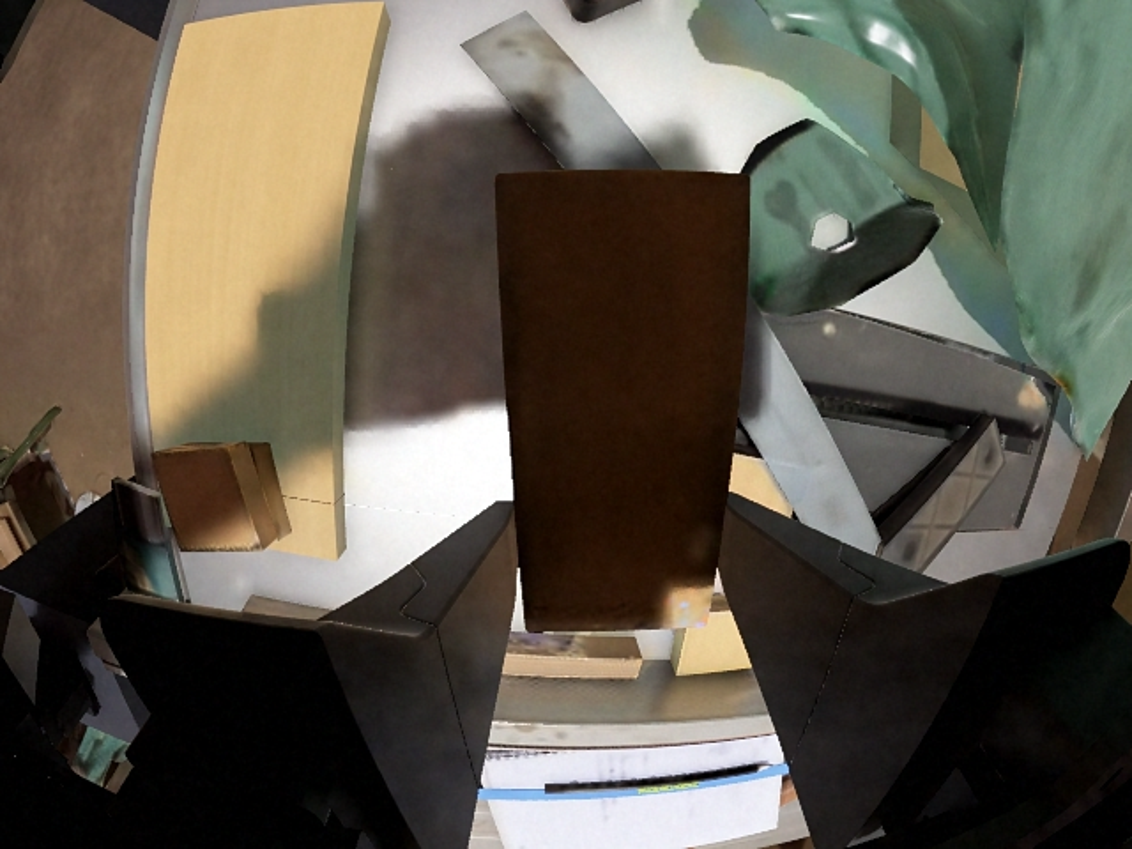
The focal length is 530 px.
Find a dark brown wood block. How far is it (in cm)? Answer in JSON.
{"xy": [605, 446], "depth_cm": 9.3}
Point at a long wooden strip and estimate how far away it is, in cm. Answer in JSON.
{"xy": [593, 651], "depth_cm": 25.1}
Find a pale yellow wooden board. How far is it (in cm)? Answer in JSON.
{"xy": [227, 131], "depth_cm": 16.2}
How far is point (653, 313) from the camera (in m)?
0.085
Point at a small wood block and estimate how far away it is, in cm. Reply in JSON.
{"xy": [200, 506], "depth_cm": 17.6}
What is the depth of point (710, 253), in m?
0.082
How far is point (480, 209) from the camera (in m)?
0.200
